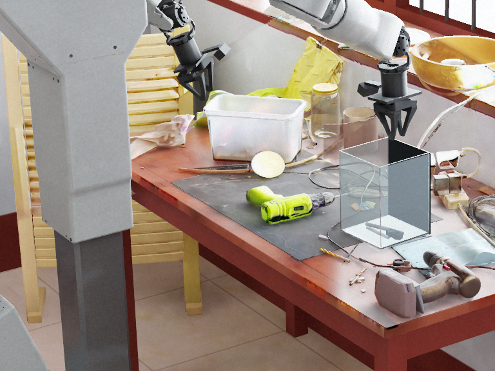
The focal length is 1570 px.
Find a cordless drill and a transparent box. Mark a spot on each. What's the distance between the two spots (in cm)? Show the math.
Cordless drill: at (392, 299), depth ≈ 323.5 cm
Transparent box: at (372, 192), depth ≈ 351.9 cm
Offset across the image ≈ 22.0 cm
Depth offset = 351.9 − 323.5 = 28.4 cm
Straight-line distance = √(offset across the image² + depth offset²) = √(22.0² + 28.4²) = 35.9 cm
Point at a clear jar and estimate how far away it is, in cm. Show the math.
Position in the image: (324, 104)
Edge pixels: (311, 115), (339, 115)
Size in pixels = 339 − 311 = 28 px
Real size ≈ 7.6 cm
Distance = focal length × real size / size in pixels = 1570 × 7.6 / 28 = 426.1 cm
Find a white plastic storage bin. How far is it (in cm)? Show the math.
Position in the image: (227, 116)
Edge pixels: (208, 126), (302, 133)
Size in pixels = √((302 − 208)² + (133 − 126)²) = 94 px
Real size ≈ 24.5 cm
Distance = focal length × real size / size in pixels = 1570 × 24.5 / 94 = 409.2 cm
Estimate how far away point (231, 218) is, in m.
3.756
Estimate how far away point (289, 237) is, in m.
3.636
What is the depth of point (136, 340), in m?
4.465
